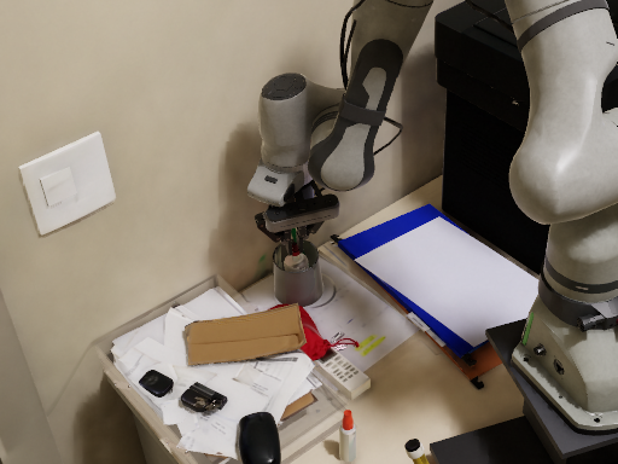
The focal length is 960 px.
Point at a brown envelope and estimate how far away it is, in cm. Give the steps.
Pixel: (226, 334)
Edges: (188, 345), (302, 326)
Apparent size = sqrt((302 - 188)^2 + (345 - 326)^2) = 116 px
Physical size ≈ 19.6 cm
Depth = focal length * physical size / apparent size = 960 * 19.6 / 116 = 162.2 cm
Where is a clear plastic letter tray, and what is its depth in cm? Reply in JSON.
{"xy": [161, 427], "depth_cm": 152.6}
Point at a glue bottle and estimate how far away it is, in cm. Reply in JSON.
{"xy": [347, 456], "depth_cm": 149.7}
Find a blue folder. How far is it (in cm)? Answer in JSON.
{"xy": [383, 237], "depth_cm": 185.9}
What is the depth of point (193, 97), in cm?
151.1
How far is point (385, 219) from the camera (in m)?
1.94
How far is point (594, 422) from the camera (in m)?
1.28
